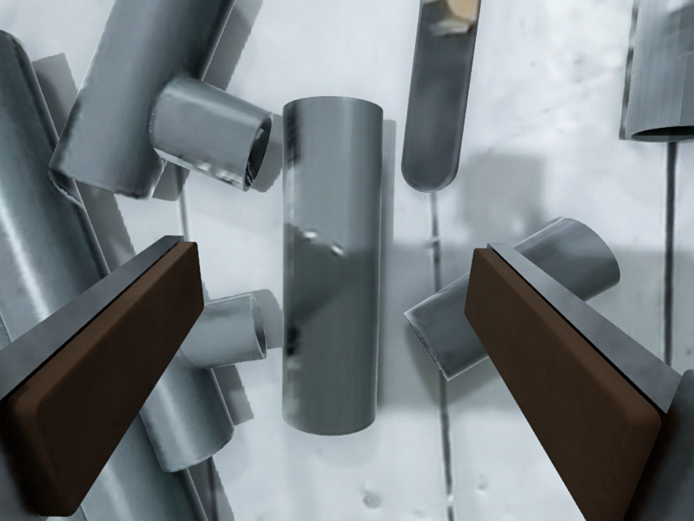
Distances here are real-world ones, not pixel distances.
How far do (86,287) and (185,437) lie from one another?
5.9 centimetres

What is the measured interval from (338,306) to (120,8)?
109 mm

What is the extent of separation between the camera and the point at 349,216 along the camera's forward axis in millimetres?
121

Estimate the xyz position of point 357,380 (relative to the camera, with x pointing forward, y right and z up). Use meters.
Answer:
(0.128, 0.003, -0.038)

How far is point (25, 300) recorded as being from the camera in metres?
0.121

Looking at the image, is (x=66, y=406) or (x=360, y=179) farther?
(x=360, y=179)

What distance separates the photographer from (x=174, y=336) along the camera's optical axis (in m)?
0.068

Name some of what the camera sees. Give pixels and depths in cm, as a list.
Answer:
- grey pipe fitting (120, 134): 12.1 cm

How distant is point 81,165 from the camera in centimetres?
12.0

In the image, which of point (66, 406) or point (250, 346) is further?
point (250, 346)

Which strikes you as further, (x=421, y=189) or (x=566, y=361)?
(x=421, y=189)

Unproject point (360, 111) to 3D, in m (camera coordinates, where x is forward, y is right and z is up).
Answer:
(0.119, 0.004, 0.044)

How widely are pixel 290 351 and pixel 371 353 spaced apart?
26 millimetres

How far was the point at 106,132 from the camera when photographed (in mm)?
119

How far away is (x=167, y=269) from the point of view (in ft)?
0.214

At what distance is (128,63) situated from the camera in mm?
117

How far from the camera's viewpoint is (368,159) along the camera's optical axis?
12.3 cm

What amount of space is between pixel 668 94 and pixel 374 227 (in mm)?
102
